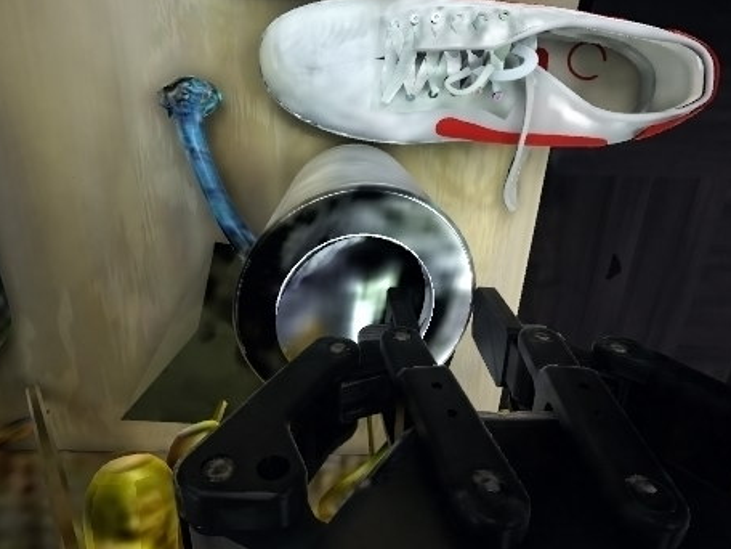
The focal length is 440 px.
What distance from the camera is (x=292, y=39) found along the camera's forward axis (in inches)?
9.38

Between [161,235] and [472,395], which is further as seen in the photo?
[472,395]

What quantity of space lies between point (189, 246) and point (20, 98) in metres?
0.138

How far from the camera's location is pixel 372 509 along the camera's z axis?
7.6cm

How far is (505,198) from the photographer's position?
283mm

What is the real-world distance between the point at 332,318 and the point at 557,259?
124.0cm

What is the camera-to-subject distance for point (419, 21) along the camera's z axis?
223 millimetres

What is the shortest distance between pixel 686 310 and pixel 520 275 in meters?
1.331

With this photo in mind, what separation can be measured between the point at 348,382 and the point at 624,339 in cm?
7.9

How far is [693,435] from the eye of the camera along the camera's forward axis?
0.108 meters

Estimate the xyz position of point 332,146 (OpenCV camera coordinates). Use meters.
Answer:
(-0.022, -0.086, 0.297)

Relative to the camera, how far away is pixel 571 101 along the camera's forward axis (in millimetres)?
237

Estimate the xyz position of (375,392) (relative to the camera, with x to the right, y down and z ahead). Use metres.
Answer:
(0.003, 0.033, 0.124)

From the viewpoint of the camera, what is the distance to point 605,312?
134.6cm

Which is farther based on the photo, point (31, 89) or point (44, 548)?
point (44, 548)

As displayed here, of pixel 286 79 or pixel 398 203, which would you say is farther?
pixel 286 79

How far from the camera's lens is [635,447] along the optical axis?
0.082 meters

